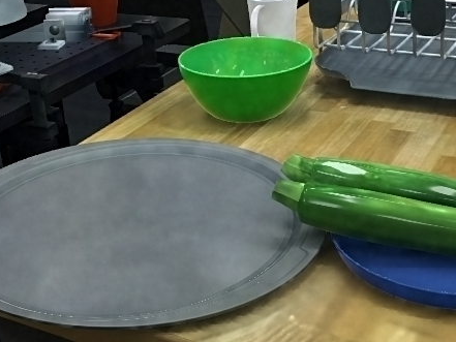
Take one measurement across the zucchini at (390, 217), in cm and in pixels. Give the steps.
Actual span ≈ 3.9 cm
Edge pixels: (385, 244), (395, 195)
Span in pixels = sqrt((395 - 385)^2 + (244 - 195)^2) = 50 px
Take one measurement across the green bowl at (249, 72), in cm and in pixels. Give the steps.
Actual span ≈ 13.8 cm
Edge pixels: (184, 80), (306, 80)
Span in pixels = 306 - 184 = 122 px
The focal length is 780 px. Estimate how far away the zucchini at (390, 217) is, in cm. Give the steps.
Distance from the camera = focal length * actual span / span in pixels = 780 * 3.9 / 50 = 60.8 cm
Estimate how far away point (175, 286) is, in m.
0.60
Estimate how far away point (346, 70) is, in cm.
98.1
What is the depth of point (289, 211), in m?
0.70
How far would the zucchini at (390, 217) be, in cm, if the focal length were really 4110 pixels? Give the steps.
Distance from the camera = focal length * actual span / span in pixels = 4110 * 3.9 / 50 = 320.6 cm
